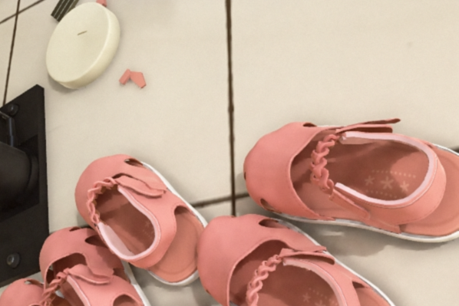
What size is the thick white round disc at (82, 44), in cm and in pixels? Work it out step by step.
True size ≈ 9.0 cm
Opposite edges: (60, 83), (105, 7)
Size in the image = √((105 - 60)² + (83 - 7)²) = 88 px
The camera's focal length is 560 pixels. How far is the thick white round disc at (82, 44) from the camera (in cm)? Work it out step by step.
Depth = focal length × true size / size in the image = 560 × 9.0 / 88 = 57.3 cm
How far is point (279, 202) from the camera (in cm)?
36.7
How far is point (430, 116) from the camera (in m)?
0.361
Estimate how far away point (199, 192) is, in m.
0.452
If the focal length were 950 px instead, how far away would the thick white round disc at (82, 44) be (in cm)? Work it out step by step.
Depth = focal length × true size / size in the image = 950 × 9.0 / 88 = 97.2 cm
